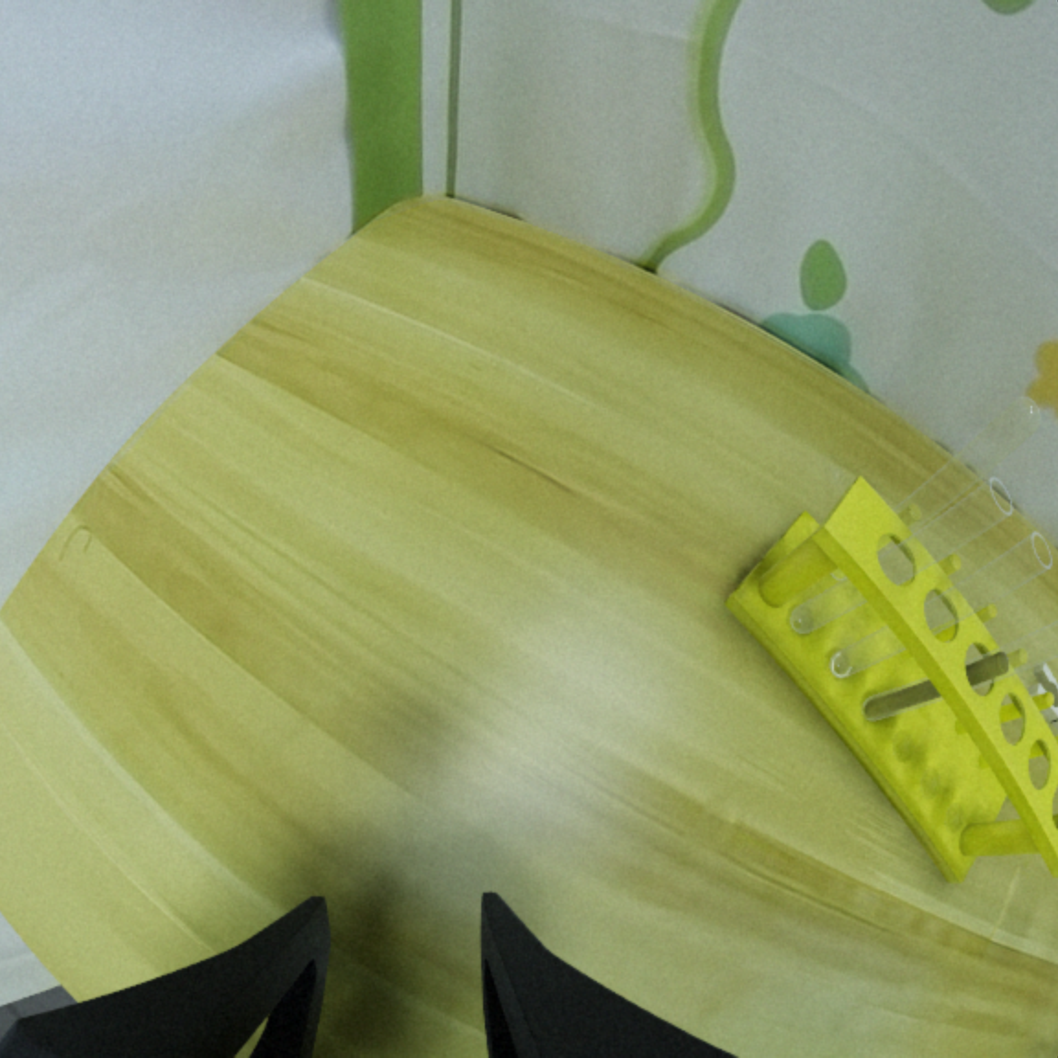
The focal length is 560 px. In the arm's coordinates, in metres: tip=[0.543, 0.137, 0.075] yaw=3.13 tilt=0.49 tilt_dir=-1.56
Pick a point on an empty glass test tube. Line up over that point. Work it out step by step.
Empty glass test tube: at (910, 509)
Going straight down, the gripper lands at: (429, 849)
Error right in the image ≈ 0.213 m
Error up in the image ≈ 0.121 m
Image right, in the arm's axes = (cos(yaw), sin(yaw)) = (cos(3.13), sin(3.13)) = (-1.000, 0.012)
Image up, in the arm's axes = (-sin(yaw), cos(yaw)) = (-0.012, -1.000)
Move = error right · image right + error up · image up = 0.213 · (-1.000, 0.012) + 0.121 · (-0.012, -1.000) = (-0.214, -0.118) m
New position = tip + move = (0.543, 0.137) + (-0.214, -0.118) = (0.329, 0.019) m
Distance to move = √((-0.214)² + (-0.118)²) = 0.244 m
Lined up before the move (within 0.02 m)? 0.244 ≥ 0.02, so no
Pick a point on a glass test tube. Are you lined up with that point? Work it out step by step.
Glass test tube: at (990, 673)
Going straight down, the gripper lands at: (429, 849)
Error right in the image ≈ 0.228 m
Error up in the image ≈ 0.043 m
Image right, in the arm's axes = (cos(yaw), sin(yaw)) = (cos(3.13), sin(3.13)) = (-1.000, 0.012)
Image up, in the arm's axes = (-sin(yaw), cos(yaw)) = (-0.012, -1.000)
Move = error right · image right + error up · image up = 0.228 · (-1.000, 0.012) + 0.043 · (-0.012, -1.000) = (-0.229, -0.040) m
New position = tip + move = (0.543, 0.137) + (-0.229, -0.040) = (0.314, 0.097) m
Distance to move = √((-0.229)² + (-0.040)²) = 0.232 m
Lined up (within 0.02 m)? 0.232 ≥ 0.02, so no
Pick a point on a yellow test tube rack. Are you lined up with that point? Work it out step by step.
Yellow test tube rack: at (941, 774)
Going straight down, the gripper lands at: (429, 849)
Error right in the image ≈ 0.276 m
Error up in the image ≈ -0.002 m
Image right, in the arm's axes = (cos(yaw), sin(yaw)) = (cos(3.13), sin(3.13)) = (-1.000, 0.012)
Image up, in the arm's axes = (-sin(yaw), cos(yaw)) = (-0.012, -1.000)
Move = error right · image right + error up · image up = 0.276 · (-1.000, 0.012) + (-0.002) · (-0.012, -1.000) = (-0.276, 0.005) m
New position = tip + move = (0.543, 0.137) + (-0.276, 0.005) = (0.267, 0.142) m
Distance to move = √((-0.276)² + 0.005²) = 0.276 m
Lined up (within 0.02 m)? 0.276 ≥ 0.02, so no
